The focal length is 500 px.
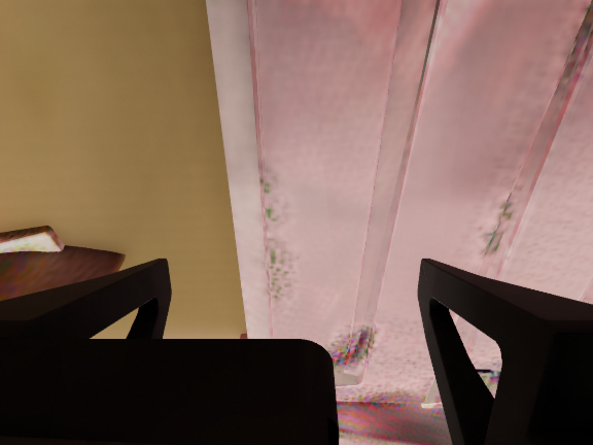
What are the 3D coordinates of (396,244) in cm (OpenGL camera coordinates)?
(3.8, -0.8, -18.8)

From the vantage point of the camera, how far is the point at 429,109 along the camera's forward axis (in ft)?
0.479

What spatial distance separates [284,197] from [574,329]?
10.3 centimetres

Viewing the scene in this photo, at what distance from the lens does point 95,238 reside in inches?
9.63

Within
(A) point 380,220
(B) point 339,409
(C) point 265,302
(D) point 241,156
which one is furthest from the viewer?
(B) point 339,409

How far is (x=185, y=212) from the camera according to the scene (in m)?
0.233

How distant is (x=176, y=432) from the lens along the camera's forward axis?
0.066 m

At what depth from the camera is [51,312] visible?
0.092 meters

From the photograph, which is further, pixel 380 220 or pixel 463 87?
pixel 380 220

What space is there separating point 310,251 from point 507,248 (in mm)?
76

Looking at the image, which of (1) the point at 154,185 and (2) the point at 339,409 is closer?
(1) the point at 154,185

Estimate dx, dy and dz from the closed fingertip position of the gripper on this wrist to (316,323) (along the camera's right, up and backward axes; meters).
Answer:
(0.010, -0.028, -0.061)

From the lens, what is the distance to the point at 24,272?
0.234 m

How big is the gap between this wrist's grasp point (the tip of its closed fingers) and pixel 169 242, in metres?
0.106

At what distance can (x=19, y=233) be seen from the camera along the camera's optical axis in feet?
0.778

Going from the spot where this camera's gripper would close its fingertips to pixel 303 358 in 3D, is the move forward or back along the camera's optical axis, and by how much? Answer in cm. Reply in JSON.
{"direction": "back", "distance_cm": 8.6}

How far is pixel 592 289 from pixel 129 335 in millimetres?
188

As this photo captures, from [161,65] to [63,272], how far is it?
0.117 m

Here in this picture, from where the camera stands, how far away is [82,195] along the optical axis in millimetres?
225

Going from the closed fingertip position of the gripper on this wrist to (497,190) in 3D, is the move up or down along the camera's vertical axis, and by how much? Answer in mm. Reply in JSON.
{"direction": "up", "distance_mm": 29}

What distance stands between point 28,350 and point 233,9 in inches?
3.62

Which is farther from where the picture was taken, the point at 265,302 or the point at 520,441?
the point at 265,302

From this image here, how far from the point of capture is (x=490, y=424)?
0.351 ft

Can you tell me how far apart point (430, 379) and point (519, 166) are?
142 mm

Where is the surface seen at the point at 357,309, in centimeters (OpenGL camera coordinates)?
(2.7, -3.9, -22.2)

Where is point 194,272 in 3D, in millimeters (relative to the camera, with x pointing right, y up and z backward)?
(-54, -27, -264)

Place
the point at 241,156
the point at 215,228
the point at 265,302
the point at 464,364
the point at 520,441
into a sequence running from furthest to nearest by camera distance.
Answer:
1. the point at 215,228
2. the point at 265,302
3. the point at 241,156
4. the point at 464,364
5. the point at 520,441
